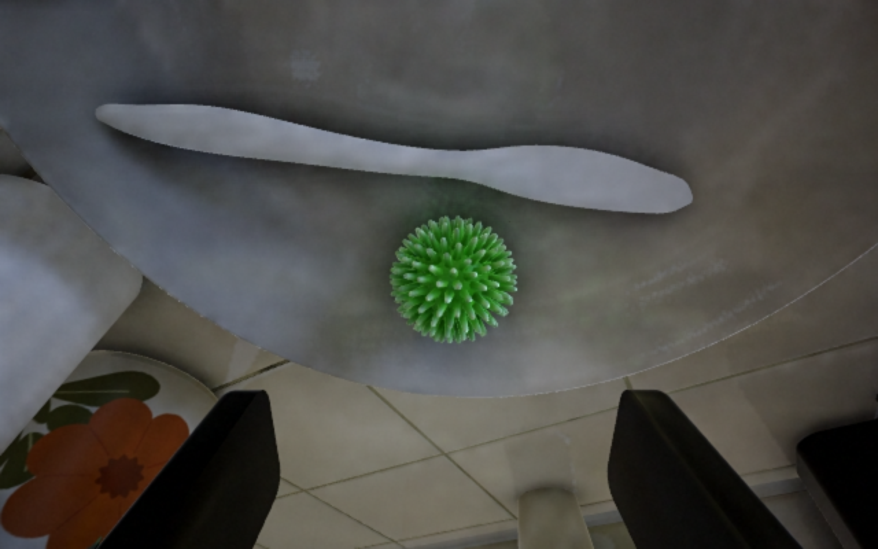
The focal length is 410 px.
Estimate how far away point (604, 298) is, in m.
0.138
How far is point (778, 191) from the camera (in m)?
0.111
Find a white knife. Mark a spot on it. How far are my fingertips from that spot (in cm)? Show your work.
Where the fingertips would meet: at (441, 416), depth ≈ 7.7 cm
White knife: at (283, 139), depth ≈ 9.8 cm
Ahead = object depth - fingertip depth = 9.8 - 7.7 = 2.1 cm
Right of the fingertips ≈ -3.8 cm
Down from the fingertips ≈ -6.0 cm
Distance = √(ahead² + right² + down²) = √(2.1² + (-3.8)² + (-6.0)²) = 7.4 cm
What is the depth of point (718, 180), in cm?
11.5
